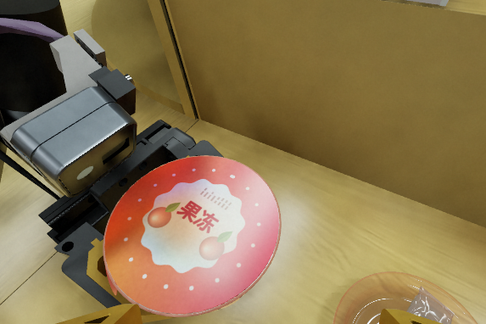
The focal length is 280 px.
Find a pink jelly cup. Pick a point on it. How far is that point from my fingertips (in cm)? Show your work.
Where the fingertips would meet: at (260, 316), depth ≈ 9.1 cm
Pink jelly cup: at (187, 217), depth ≈ 14.3 cm
Ahead = object depth − fingertip depth = 14.3 − 9.1 = 5.2 cm
Right of the fingertips ≈ -3.7 cm
Down from the fingertips ≈ -2.5 cm
Straight-line distance = √(ahead² + right² + down²) = √(5.2² + (-3.7)² + (-2.5)²) = 6.9 cm
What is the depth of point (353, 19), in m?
0.167
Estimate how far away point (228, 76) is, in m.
0.254
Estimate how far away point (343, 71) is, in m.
0.193
